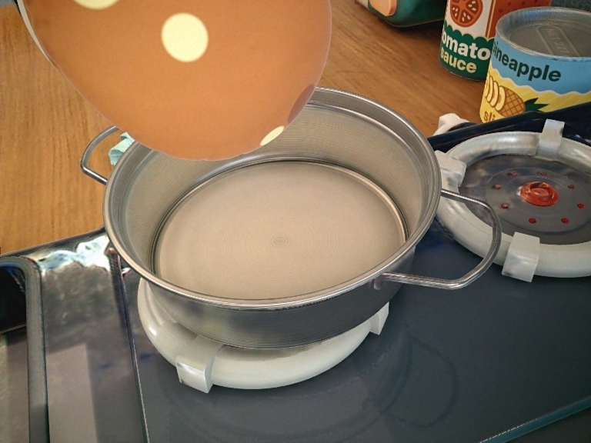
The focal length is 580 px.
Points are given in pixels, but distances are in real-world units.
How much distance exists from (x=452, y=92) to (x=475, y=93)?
1.5cm

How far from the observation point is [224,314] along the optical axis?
0.492 feet

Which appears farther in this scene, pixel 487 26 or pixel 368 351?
pixel 487 26

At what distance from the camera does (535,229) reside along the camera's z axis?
205 millimetres

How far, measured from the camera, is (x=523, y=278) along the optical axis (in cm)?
19.1

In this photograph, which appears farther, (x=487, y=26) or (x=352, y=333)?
(x=487, y=26)

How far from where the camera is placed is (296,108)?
0.372ft

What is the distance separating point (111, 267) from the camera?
8.16 inches

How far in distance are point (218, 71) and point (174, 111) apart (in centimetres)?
1.0

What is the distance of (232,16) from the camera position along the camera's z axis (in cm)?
9.4

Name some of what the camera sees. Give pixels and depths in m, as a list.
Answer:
- silver container (345, 239): 0.192 m

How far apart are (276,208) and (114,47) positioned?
11.9 centimetres

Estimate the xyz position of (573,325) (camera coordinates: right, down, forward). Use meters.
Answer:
(0.085, 0.032, 0.177)

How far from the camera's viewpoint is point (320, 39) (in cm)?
11.0

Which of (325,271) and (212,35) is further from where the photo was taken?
(325,271)

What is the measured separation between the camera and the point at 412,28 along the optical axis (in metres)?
0.454

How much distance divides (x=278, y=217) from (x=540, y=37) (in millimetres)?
212

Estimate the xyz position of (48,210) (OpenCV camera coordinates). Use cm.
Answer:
(-12.9, -0.6, 30.3)
